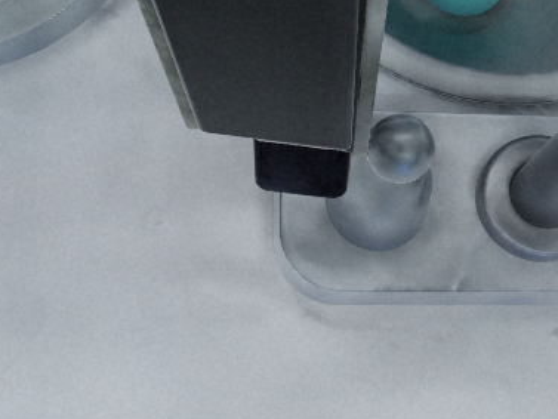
Q1. Compared with point x=55, y=339, is point x=546, y=27 closer to the camera? True or false?
A1. False

Q2. Need depth of point x=437, y=85 from the camera. Tell me briefly.
A2. Roughly 27.0 cm.

Q3. Can you tell if point x=342, y=316 is more than 18 cm away from the camera? True or false?
A3. True

Q4. How far from the camera would you say point x=424, y=376 is? Tell me briefly.
A4. 24.6 cm from the camera.

Q5. Could you work out the distance between point x=151, y=404 and point x=437, y=85? Tell me briefly.
A5. I'd say 13.4 cm.

Q6. Estimate the true distance between point x=342, y=316 and point x=55, y=339. Tell me briefly.
A6. I get 8.4 cm.

Q7. Is point x=151, y=404 less than 30 cm out from the lens? True or false?
A7. True

